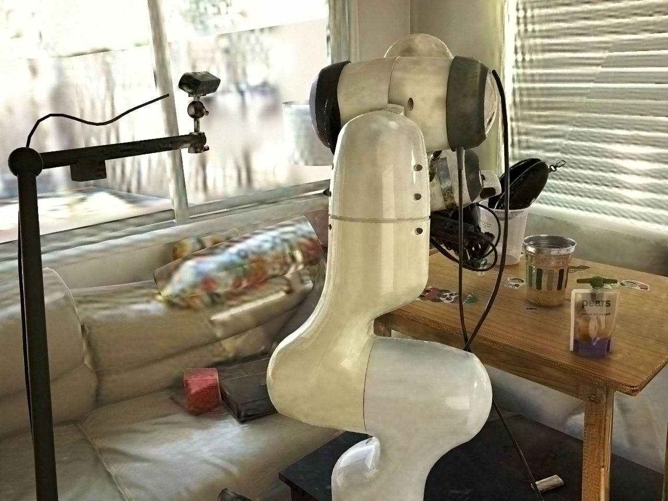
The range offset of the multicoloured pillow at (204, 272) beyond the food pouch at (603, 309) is 1.276m.
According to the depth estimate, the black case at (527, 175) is 1.331m from the camera.
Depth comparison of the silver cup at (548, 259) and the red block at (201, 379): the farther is the red block.
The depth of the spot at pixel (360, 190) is 0.604m.
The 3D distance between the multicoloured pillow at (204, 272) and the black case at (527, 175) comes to 1.308m.
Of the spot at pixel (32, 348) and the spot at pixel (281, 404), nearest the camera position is the spot at pixel (281, 404).
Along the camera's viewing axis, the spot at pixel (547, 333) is 1.068m out.
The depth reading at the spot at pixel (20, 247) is 0.863m.
